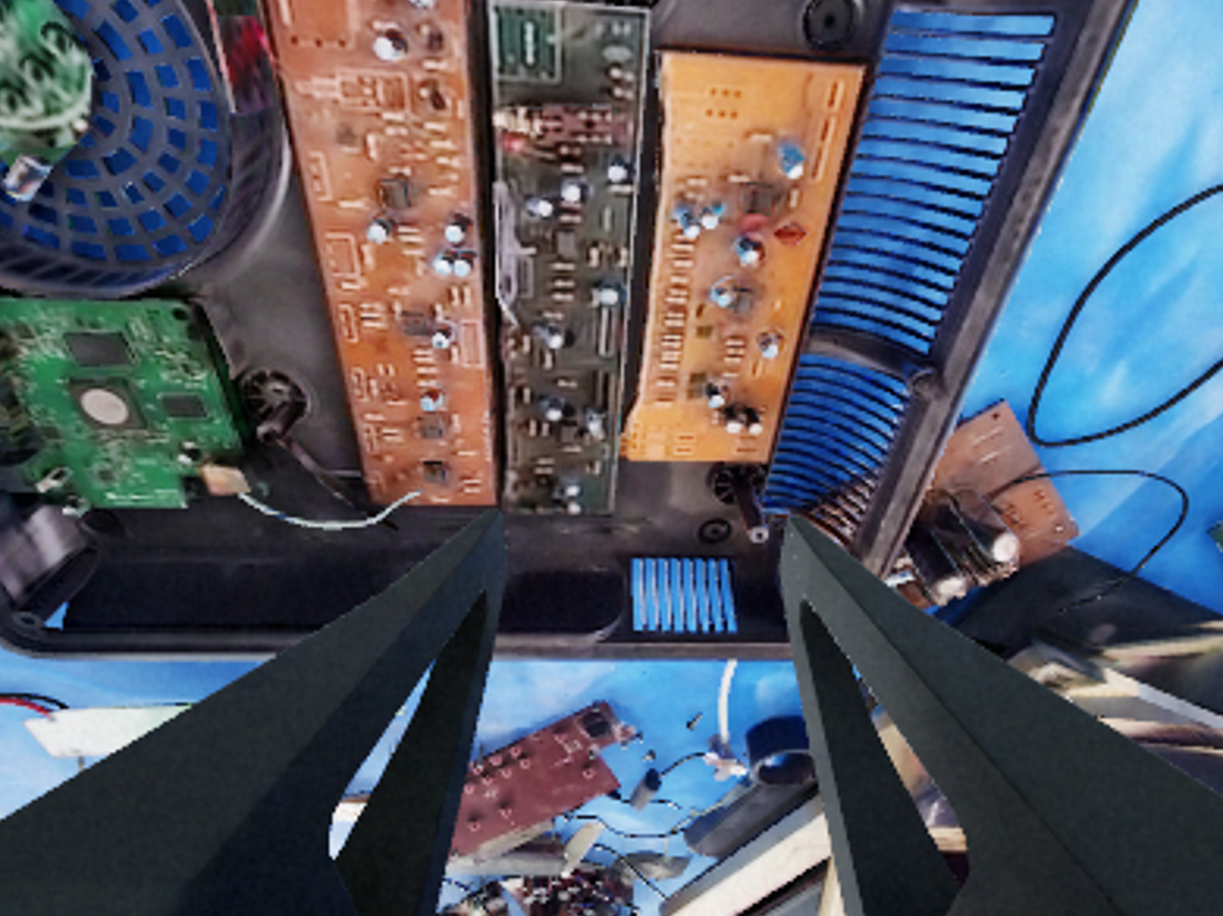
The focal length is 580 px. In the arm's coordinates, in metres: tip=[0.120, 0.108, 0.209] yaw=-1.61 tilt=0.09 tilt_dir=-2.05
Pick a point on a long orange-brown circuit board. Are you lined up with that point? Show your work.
Long orange-brown circuit board: pixel (381, 145)
Going straight down, the gripper lands at: (617, 308)
Offset right in the picture ≈ -0.073 m
Offset up in the picture ≈ 0.056 m
Picture right, in the arm's axes = (cos(yaw), sin(yaw)) = (cos(-1.61), sin(-1.61)) = (-0.039, -0.999)
Picture up, in the arm's axes = (-sin(yaw), cos(yaw)) = (0.999, -0.039)
Move = offset right × picture right + offset up × picture up = -0.073 × (-0.039, -0.999) + 0.056 × (0.999, -0.039) = (0.059, 0.071) m
Goal = tip + move = (0.120, 0.108) + (0.059, 0.071) = (0.179, 0.179) m
Distance to move = √(0.059² + 0.071²) = 0.092 m
Lined up (within 0.02 m)? 0.092 ≥ 0.02, so no
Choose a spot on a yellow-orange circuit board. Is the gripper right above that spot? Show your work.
Yellow-orange circuit board: pixel (729, 280)
Going straight down, the gripper lands at: (617, 308)
Offset right in the picture ≈ 0.041 m
Offset up in the picture ≈ 0.010 m
Picture right, in the arm's axes = (cos(yaw), sin(yaw)) = (cos(-1.61), sin(-1.61)) = (-0.039, -0.999)
Picture up, in the arm's axes = (-sin(yaw), cos(yaw)) = (0.999, -0.039)
Move = offset right × picture right + offset up × picture up = 0.041 × (-0.039, -0.999) + 0.010 × (0.999, -0.039) = (0.008, -0.041) m
Goal = tip + move = (0.120, 0.108) + (0.008, -0.041) = (0.128, 0.067) m
Distance to move = √(0.008² + (-0.041)²) = 0.042 m
Lined up (within 0.02 m)? 0.042 ≥ 0.02, so no
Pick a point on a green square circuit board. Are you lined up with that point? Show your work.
Green square circuit board: pixel (89, 406)
Going straight down, the gripper lands at: (617, 308)
Offset right in the picture ≈ -0.196 m
Offset up in the picture ≈ -0.033 m
Picture right, in the arm's axes = (cos(yaw), sin(yaw)) = (cos(-1.61), sin(-1.61)) = (-0.039, -0.999)
Picture up, in the arm's axes = (-sin(yaw), cos(yaw)) = (0.999, -0.039)
Move = offset right × picture right + offset up × picture up = -0.196 × (-0.039, -0.999) + (-0.033) × (0.999, -0.039) = (-0.025, 0.197) m
Goal = tip + move = (0.120, 0.108) + (-0.025, 0.197) = (0.095, 0.305) m
Distance to move = √((-0.025)² + 0.197²) = 0.199 m
Lined up (within 0.02 m)? 0.199 ≥ 0.02, so no
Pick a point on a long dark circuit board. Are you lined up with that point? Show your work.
Long dark circuit board: pixel (562, 64)
Going straight down, the gripper lands at: (617, 308)
Offset right in the picture ≈ -0.015 m
Offset up in the picture ≈ 0.078 m
Picture right, in the arm's axes = (cos(yaw), sin(yaw)) = (cos(-1.61), sin(-1.61)) = (-0.039, -0.999)
Picture up, in the arm's axes = (-sin(yaw), cos(yaw)) = (0.999, -0.039)
Move = offset right × picture right + offset up × picture up = -0.015 × (-0.039, -0.999) + 0.078 × (0.999, -0.039) = (0.079, 0.012) m
Goal = tip + move = (0.120, 0.108) + (0.079, 0.012) = (0.199, 0.120) m
Distance to move = √(0.079² + 0.012²) = 0.080 m
Lined up (within 0.02 m)? 0.080 ≥ 0.02, so no
